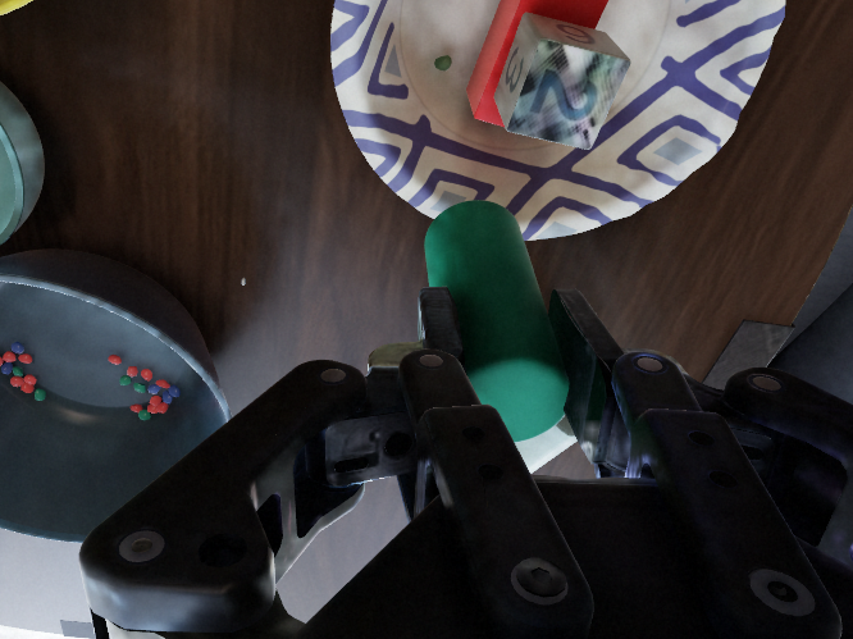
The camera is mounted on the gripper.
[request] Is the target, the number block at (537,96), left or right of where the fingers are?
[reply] right
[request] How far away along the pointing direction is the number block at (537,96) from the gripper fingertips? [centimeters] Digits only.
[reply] 6.8
